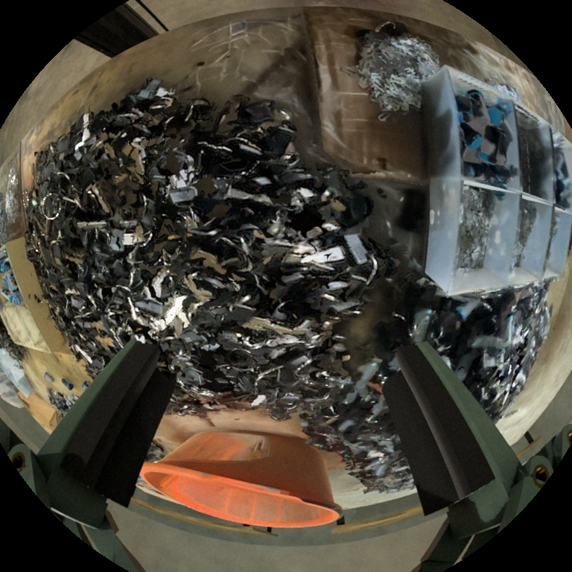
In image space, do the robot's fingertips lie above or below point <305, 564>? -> above
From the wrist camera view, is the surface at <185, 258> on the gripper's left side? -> yep
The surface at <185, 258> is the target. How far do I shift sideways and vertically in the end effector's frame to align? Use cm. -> 6.6cm left, 1.3cm up
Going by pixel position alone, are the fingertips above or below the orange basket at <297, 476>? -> above
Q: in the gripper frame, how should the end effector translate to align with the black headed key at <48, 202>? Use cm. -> 21.7cm left, 7.9cm up
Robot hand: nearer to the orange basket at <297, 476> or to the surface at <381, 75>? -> the surface at <381, 75>
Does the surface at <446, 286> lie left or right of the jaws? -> right
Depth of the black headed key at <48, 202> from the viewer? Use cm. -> 11.3cm
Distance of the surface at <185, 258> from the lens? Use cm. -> 14.3cm
